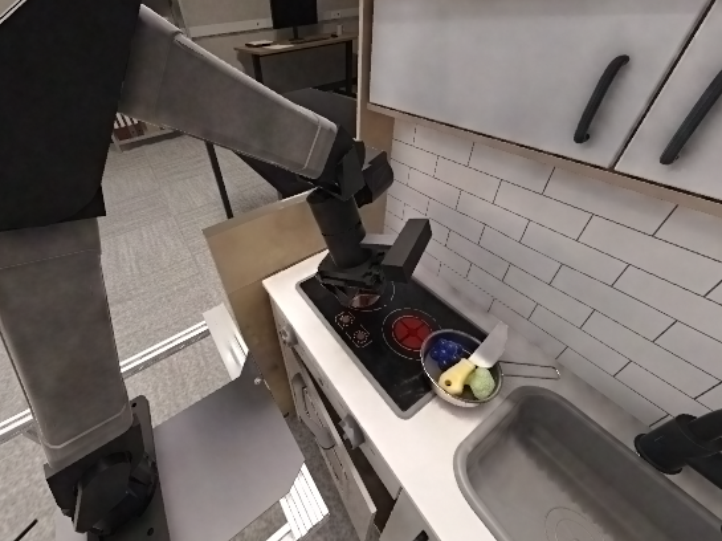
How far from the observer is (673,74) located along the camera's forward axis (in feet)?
0.733

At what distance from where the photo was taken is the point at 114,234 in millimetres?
1637

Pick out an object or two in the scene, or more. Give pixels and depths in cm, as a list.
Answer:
- oven door (325, 431): 53.8 cm
- cupboard door (549, 36): 25.1 cm
- toy knife (492, 345): 45.6 cm
- silver metal pan (456, 337): 47.8 cm

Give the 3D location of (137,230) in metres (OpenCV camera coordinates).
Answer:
(-1.480, -0.276, 1.675)

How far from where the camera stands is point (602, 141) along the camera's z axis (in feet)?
0.880

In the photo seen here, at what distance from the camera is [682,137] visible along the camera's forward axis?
0.738ft

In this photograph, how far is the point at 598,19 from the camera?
229mm

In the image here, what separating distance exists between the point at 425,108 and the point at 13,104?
37.5 centimetres

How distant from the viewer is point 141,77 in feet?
0.404

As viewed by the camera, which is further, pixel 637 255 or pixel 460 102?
pixel 637 255

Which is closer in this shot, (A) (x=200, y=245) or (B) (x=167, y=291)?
(B) (x=167, y=291)

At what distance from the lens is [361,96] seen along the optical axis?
412 mm

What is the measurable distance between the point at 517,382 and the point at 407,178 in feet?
1.110

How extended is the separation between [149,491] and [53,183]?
0.345 metres

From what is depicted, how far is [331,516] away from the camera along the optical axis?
2.959 feet

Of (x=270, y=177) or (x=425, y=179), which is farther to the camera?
(x=270, y=177)

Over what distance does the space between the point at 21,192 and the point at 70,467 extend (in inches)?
8.64

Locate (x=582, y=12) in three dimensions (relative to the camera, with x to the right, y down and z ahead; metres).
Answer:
(0.160, -0.197, 0.232)
